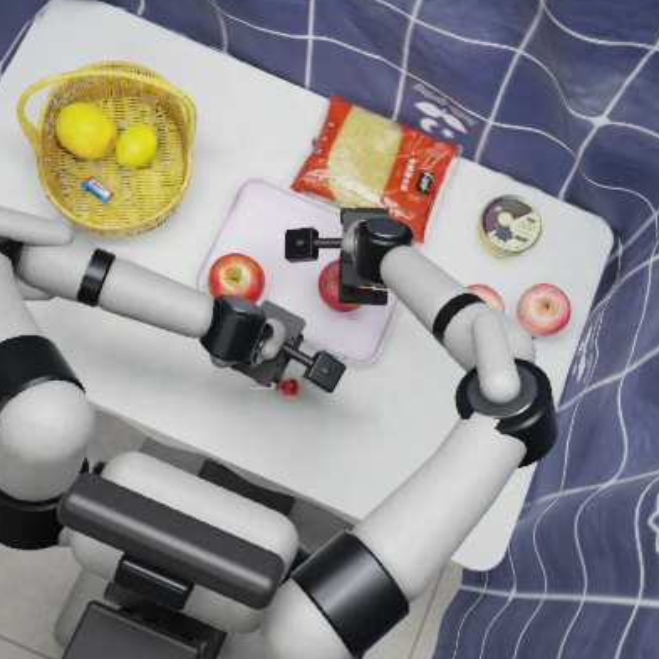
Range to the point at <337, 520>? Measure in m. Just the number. 1.86
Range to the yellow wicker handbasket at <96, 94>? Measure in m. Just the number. 1.42
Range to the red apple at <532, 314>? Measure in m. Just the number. 1.35
